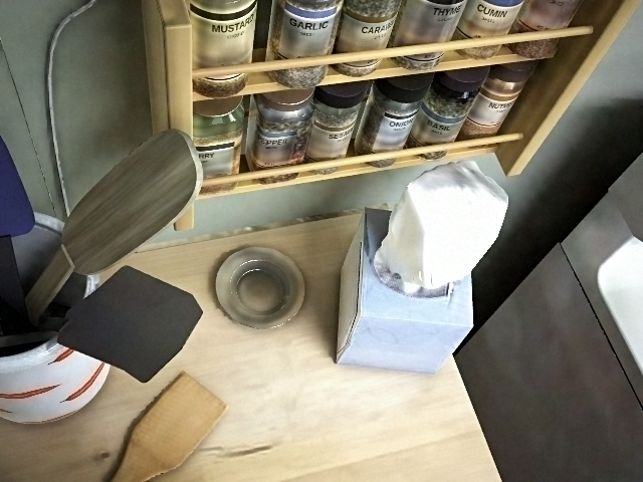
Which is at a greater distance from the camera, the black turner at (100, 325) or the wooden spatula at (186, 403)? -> wooden spatula
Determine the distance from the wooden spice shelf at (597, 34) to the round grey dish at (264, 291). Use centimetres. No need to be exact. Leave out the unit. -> 43
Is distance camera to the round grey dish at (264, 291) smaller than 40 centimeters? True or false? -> false
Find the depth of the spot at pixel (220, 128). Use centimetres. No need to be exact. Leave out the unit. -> 52
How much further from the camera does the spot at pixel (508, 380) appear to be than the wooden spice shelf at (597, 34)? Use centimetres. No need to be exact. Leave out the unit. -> 60
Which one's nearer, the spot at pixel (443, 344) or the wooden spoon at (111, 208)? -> wooden spoon at (111, 208)
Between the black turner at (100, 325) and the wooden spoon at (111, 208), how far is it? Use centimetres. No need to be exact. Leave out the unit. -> 9
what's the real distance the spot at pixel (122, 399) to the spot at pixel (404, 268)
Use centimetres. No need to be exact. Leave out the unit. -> 31
